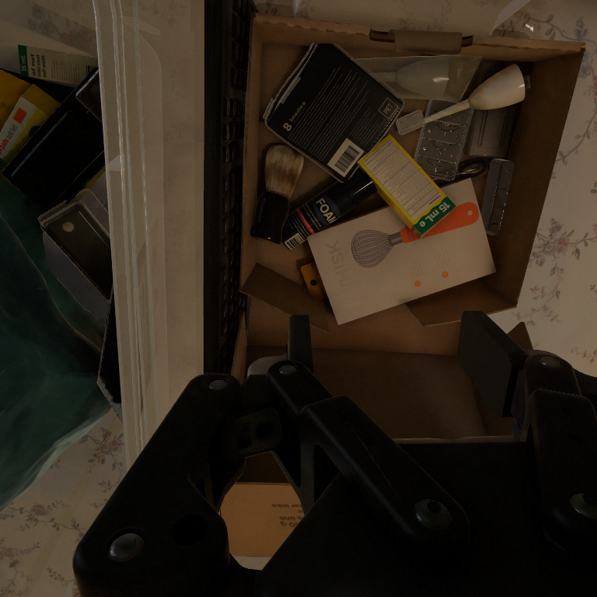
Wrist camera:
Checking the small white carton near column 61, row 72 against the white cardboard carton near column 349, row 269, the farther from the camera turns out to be the white cardboard carton.
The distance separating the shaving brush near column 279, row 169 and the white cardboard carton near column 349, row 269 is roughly 13.5 cm.
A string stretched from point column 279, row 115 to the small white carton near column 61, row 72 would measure 20.6 cm.
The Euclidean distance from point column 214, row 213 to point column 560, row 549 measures 36.0 cm.
